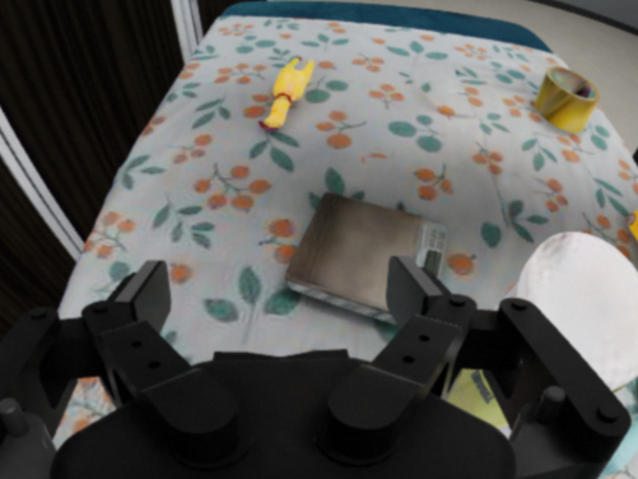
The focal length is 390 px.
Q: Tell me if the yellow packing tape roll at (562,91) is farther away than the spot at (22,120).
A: Nope.
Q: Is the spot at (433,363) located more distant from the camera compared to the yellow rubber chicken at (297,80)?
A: Nope.
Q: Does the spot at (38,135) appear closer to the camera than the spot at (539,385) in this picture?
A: Nope.
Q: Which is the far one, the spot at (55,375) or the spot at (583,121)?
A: The spot at (583,121), it's more distant.
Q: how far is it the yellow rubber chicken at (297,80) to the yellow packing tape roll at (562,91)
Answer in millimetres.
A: Just about 372 mm.
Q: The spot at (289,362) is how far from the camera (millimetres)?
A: Close to 82 mm.
